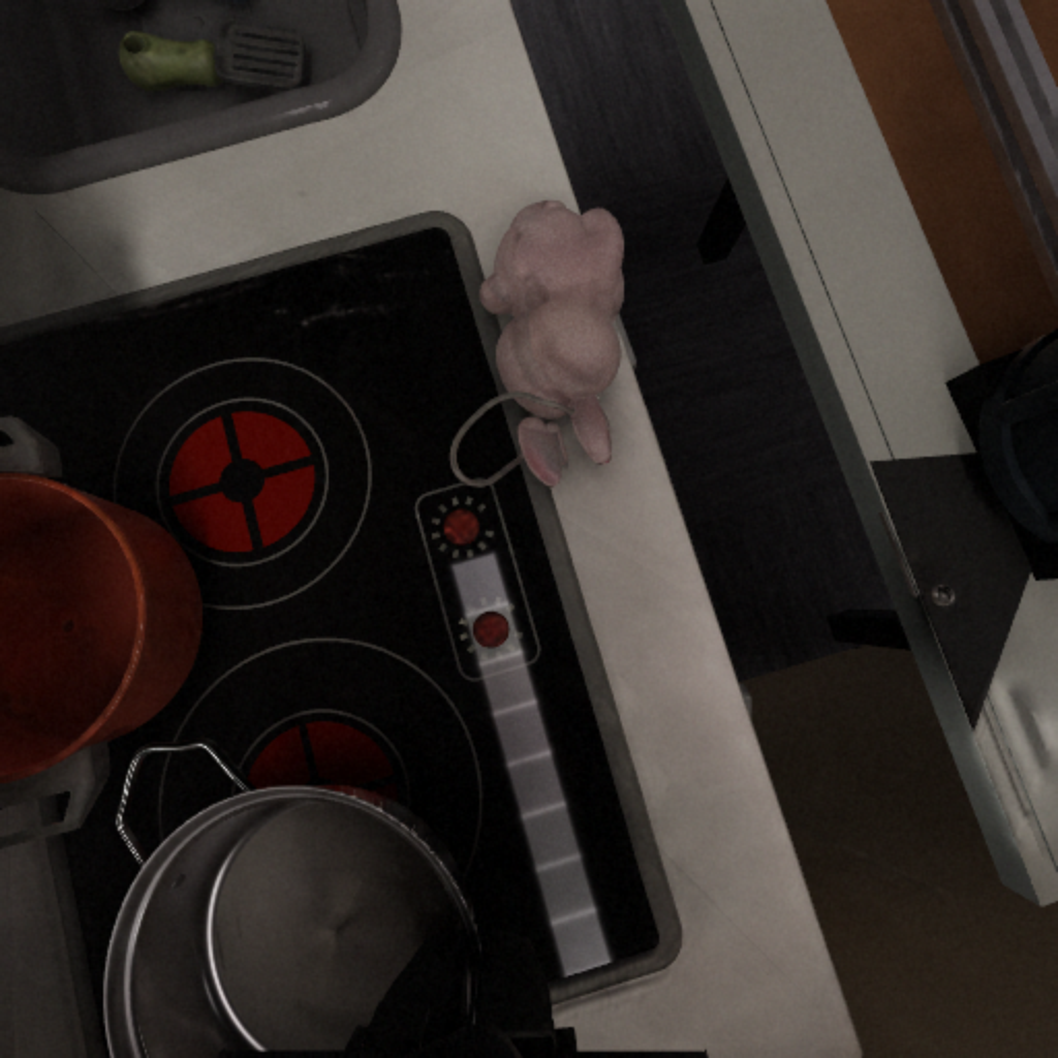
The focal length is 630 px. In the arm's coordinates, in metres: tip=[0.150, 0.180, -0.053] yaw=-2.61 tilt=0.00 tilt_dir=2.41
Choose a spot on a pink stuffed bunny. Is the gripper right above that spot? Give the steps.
Pink stuffed bunny: at (546, 279)
Where the gripper would land: (487, 901)
Offset right in the image: about 0.018 m
Offset up in the image: about 0.199 m
Image right, in the arm's axes = (cos(yaw), sin(yaw)) = (cos(-2.61), sin(-2.61)) = (-0.862, -0.507)
Image up, in the arm's axes = (-sin(yaw), cos(yaw)) = (0.507, -0.862)
Move = offset right * image right + offset up * image up = 0.018 * (-0.862, -0.507) + 0.199 * (0.507, -0.862) = (0.085, -0.181) m
Goal = tip + move = (0.150, 0.180) + (0.085, -0.181) = (0.235, -0.001) m
Distance to move = sqrt(0.085^2 + (-0.181)^2) = 0.200 m
Lined up (within 0.02 m)? 0.200 >= 0.02, so no
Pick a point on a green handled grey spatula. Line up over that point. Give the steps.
Green handled grey spatula: at (246, 56)
Where the gripper would land: (487, 901)
Offset right in the image: about -0.121 m
Offset up in the image: about 0.353 m
Image right, in the arm's axes = (cos(yaw), sin(yaw)) = (cos(-2.61), sin(-2.61)) = (-0.862, -0.507)
Image up, in the arm's axes = (-sin(yaw), cos(yaw)) = (0.507, -0.862)
Move = offset right * image right + offset up * image up = -0.121 * (-0.862, -0.507) + 0.353 * (0.507, -0.862) = (0.283, -0.243) m
Goal = tip + move = (0.150, 0.180) + (0.283, -0.243) = (0.433, -0.063) m
Distance to move = sqrt(0.283^2 + (-0.243)^2) = 0.373 m
Lined up to begin with (within 0.02 m)? 0.373 >= 0.02, so no
